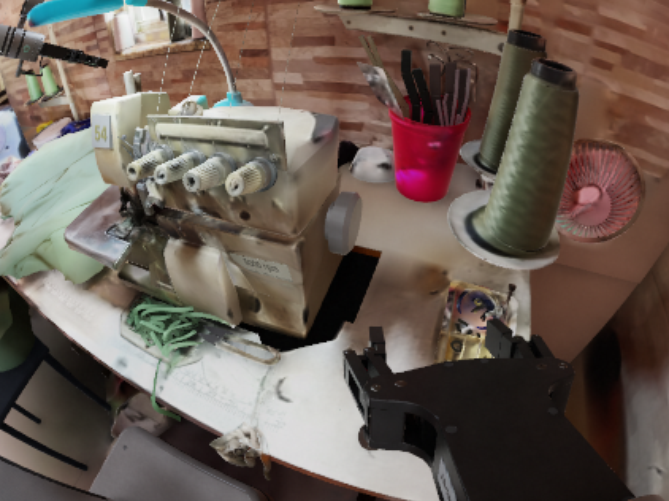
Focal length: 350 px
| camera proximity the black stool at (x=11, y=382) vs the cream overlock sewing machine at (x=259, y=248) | the cream overlock sewing machine |
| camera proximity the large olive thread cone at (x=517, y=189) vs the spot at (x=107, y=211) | the large olive thread cone at (x=517, y=189) |
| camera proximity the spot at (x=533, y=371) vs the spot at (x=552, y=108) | the spot at (x=533, y=371) |
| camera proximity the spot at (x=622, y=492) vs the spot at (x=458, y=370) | the spot at (x=622, y=492) |
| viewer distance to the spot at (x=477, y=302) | 38.2cm |
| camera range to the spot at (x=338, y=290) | 42.3cm |
